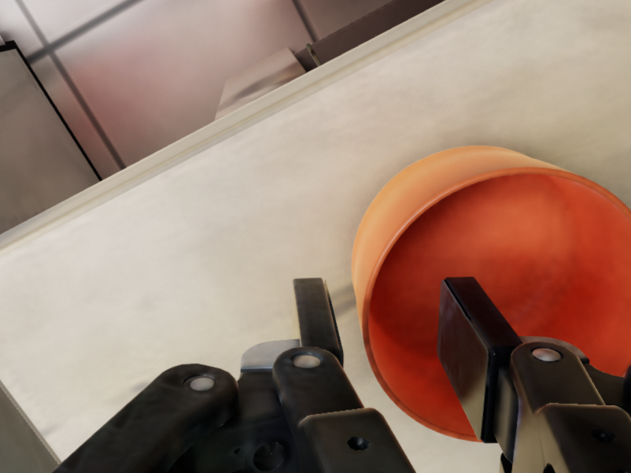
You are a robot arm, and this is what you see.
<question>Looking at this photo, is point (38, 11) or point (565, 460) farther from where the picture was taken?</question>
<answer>Point (38, 11)</answer>
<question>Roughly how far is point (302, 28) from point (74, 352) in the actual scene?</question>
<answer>~912 millimetres</answer>
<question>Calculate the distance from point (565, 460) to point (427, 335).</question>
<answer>~131 millimetres</answer>
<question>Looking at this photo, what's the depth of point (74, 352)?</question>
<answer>~225 millimetres</answer>
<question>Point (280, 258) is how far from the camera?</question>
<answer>~220 millimetres</answer>
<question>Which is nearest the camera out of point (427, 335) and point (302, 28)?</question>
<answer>Point (427, 335)</answer>
